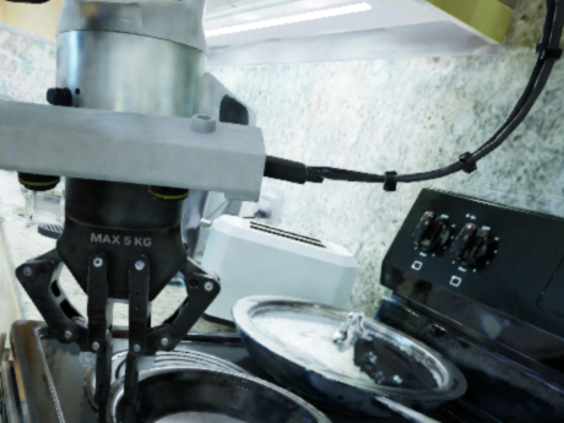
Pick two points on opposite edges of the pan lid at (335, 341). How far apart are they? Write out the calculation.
Actual size ≈ 30.8 cm
Opposite edges: (233, 307), (466, 385)
Size in the image = √((466 - 233)² + (385 - 307)²) = 246 px
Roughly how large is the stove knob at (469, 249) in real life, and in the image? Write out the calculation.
Actual size ≈ 5.3 cm
Opposite edges: (460, 263), (484, 230)
Size in the image = √((484 - 460)² + (263 - 230)²) = 41 px
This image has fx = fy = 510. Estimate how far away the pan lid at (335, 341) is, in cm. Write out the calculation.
Depth = focal length × actual size / size in the image = 510 × 30.8 / 246 = 63.9 cm
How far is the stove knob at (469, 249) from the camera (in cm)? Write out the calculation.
Depth = focal length × actual size / size in the image = 510 × 5.3 / 41 = 65.9 cm
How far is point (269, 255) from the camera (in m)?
0.904
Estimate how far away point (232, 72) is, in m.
1.605
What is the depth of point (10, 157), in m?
0.222
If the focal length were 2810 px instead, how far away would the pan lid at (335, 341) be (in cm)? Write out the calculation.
Depth = focal length × actual size / size in the image = 2810 × 30.8 / 246 = 351.8 cm
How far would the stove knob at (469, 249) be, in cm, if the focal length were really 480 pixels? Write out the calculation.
Depth = focal length × actual size / size in the image = 480 × 5.3 / 41 = 62.0 cm
